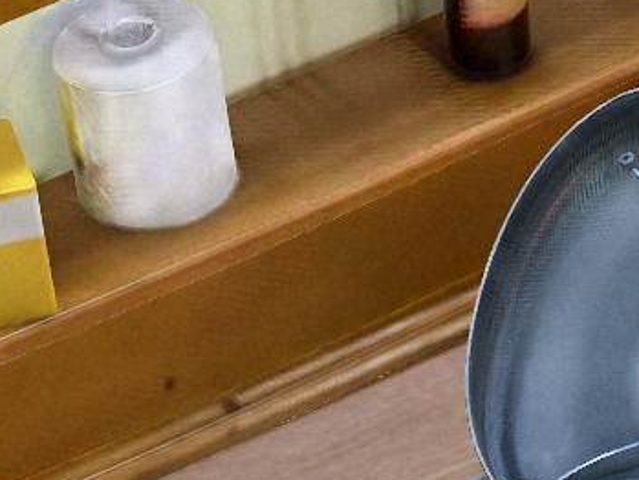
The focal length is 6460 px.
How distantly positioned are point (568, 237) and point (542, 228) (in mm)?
12

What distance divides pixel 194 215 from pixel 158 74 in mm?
78

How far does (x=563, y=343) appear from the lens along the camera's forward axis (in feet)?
9.12

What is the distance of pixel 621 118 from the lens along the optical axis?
110.74 inches

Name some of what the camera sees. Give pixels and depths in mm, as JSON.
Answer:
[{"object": "paper roll", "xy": [129, 156], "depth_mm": 2951}]

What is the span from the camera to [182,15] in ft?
9.73

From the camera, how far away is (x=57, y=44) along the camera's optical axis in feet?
9.70

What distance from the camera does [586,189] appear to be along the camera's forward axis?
2811 mm

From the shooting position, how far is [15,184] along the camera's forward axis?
9.475 feet

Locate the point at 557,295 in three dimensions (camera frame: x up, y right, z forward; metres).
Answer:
(-0.024, 0.103, 2.790)

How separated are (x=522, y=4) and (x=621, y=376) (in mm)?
314

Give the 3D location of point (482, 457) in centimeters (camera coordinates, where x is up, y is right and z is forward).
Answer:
(-9.1, 6.8, 271.0)

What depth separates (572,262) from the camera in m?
2.80

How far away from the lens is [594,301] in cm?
279.1
